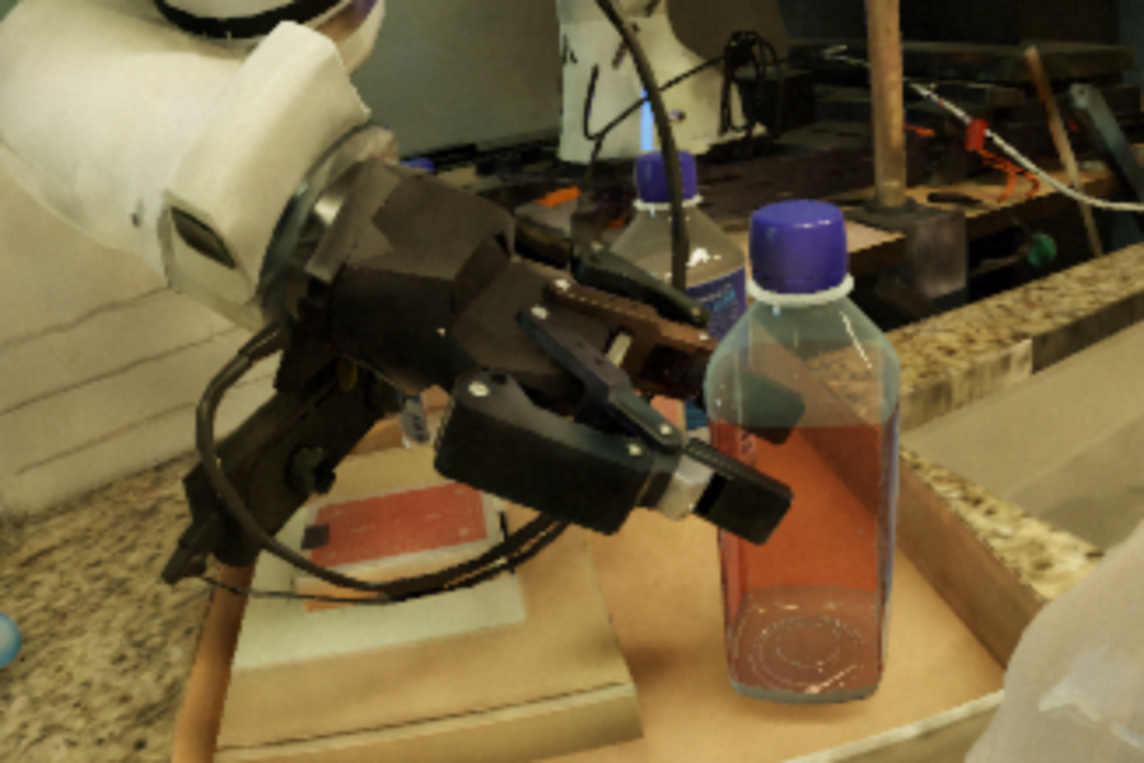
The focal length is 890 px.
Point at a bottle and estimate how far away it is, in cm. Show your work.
Location: (799, 400)
Opposite edges: (717, 451), (898, 451)
Span in pixels = 898 - 717 = 181 px
True span ≈ 5.6 cm
Depth = focal length · true span / span in pixels = 890 · 5.6 / 181 = 27.5 cm
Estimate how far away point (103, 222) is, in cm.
27.1
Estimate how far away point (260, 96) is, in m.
0.216
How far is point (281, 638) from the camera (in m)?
0.335
